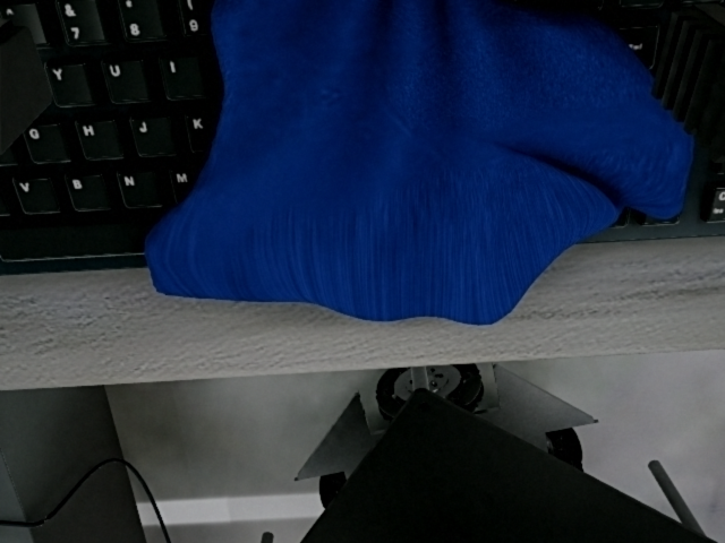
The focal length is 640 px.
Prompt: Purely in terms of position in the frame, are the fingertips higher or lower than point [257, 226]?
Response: higher

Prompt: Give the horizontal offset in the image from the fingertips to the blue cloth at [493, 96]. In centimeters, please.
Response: 4.2 cm to the right

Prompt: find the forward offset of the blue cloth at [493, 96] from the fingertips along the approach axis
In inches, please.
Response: about 3.7 in

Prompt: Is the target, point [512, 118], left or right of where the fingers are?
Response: right

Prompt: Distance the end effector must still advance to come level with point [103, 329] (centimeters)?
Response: about 11.2 cm

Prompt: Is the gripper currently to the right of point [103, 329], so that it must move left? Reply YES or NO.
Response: YES

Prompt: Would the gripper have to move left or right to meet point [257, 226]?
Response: left

